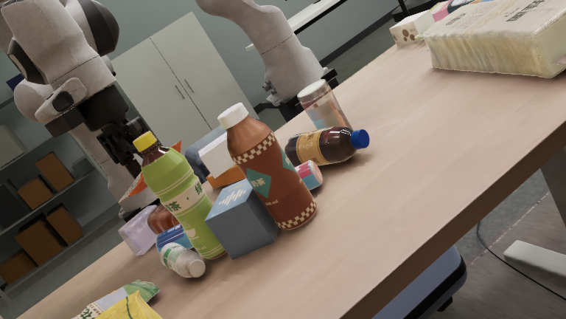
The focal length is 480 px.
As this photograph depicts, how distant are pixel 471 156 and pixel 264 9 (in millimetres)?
805

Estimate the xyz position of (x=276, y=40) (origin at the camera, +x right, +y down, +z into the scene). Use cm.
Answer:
(-1.6, -30.8, 124.3)

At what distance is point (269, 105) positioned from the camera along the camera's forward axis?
1.392 meters

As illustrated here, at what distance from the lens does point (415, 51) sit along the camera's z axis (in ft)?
3.541

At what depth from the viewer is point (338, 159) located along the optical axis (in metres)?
0.740

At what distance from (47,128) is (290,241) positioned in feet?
1.426

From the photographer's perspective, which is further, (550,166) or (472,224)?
(550,166)

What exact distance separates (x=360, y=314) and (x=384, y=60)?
0.817m

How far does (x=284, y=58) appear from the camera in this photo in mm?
1258

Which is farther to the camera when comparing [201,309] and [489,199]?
[201,309]

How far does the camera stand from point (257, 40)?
4.120 feet

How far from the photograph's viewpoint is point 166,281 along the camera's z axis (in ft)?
2.409

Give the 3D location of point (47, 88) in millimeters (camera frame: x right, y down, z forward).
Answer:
(-502, -150, 1019)

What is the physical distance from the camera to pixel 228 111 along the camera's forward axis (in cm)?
61.3

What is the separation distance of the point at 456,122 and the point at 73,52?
1.869ft

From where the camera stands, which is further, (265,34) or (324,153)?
(265,34)

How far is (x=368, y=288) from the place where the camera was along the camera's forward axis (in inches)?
18.10

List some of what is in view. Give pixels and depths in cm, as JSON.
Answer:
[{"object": "green tea bottle", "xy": [167, 175], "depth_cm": 65.1}, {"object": "brown drink bottle", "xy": [254, 162], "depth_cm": 60.9}]
